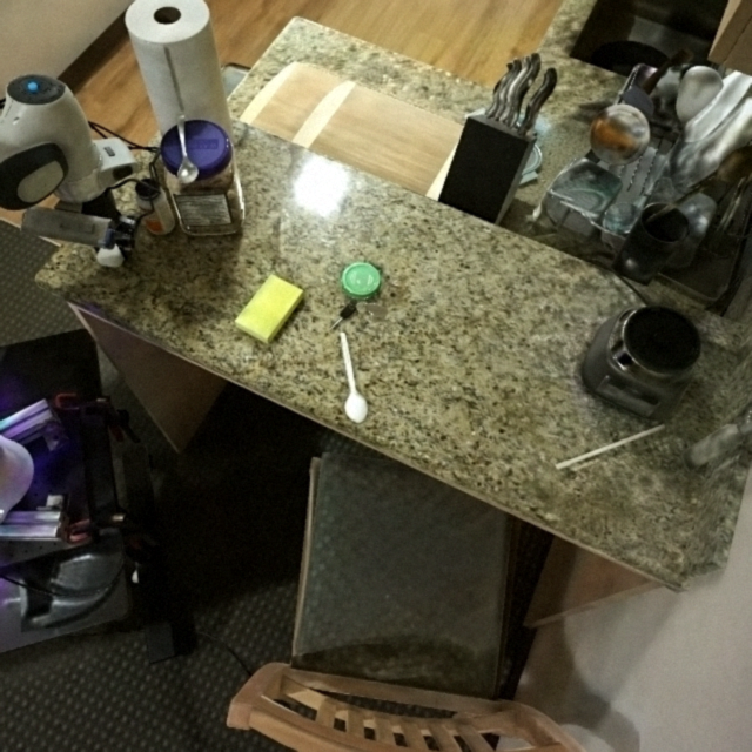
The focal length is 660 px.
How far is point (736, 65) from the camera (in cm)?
80.0
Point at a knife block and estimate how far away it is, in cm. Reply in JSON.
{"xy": [507, 145], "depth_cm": 124.8}
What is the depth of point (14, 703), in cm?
174.9
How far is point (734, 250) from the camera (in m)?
1.396
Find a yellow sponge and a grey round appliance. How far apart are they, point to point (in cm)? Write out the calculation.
Yellow sponge: at (273, 311), depth ≈ 114.6 cm
Grey round appliance: at (649, 343), depth ≈ 104.9 cm
Difference across the image ≈ 61.2 cm
Depth difference = 114.6 - 104.9 = 9.7 cm
Distance = sqrt(difference across the image^2 + depth difference^2) = sqrt(61.2^2 + 9.7^2) = 62.0 cm
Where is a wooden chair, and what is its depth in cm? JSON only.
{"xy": [363, 592], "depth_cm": 128.4}
